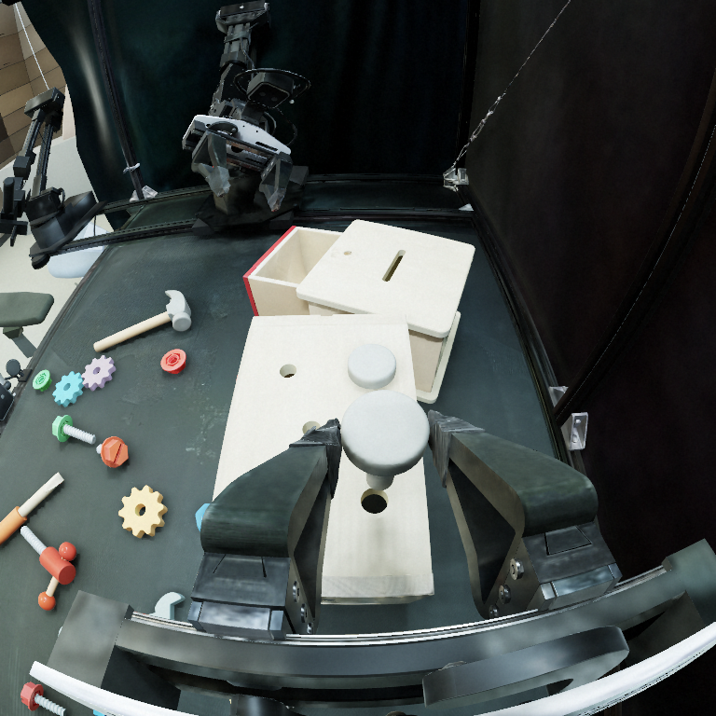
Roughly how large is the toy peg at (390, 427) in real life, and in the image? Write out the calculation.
True size ~ 3.4 cm
Endpoints: (350, 461), (418, 404)
Apparent size = sqrt((418 - 350)**2 + (461 - 404)**2) = 89 px
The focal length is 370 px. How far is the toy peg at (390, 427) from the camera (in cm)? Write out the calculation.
Depth = focal length * true size / apparent size = 370 * 3.4 / 89 = 14.1 cm
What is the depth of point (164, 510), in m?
0.307
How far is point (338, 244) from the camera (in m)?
0.394
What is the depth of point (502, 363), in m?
0.426
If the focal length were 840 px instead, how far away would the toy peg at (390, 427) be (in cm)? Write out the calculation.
Depth = focal length * true size / apparent size = 840 * 3.4 / 89 = 32.1 cm
